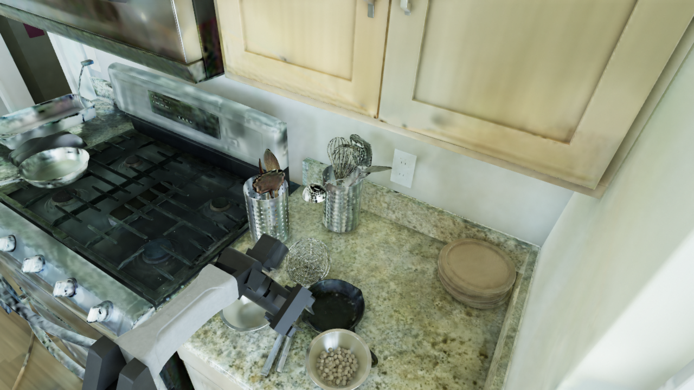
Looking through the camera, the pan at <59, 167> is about 51 inches away.
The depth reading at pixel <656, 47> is 18 inches.
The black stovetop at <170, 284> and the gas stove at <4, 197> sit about 27 inches from each other.
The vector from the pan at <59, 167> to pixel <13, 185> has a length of 5 inches.
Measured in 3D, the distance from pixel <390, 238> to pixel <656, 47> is 32 inches.
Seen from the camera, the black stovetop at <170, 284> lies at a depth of 38 inches.
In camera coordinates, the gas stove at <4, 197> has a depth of 47 inches.
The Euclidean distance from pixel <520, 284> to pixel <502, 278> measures 2 inches.
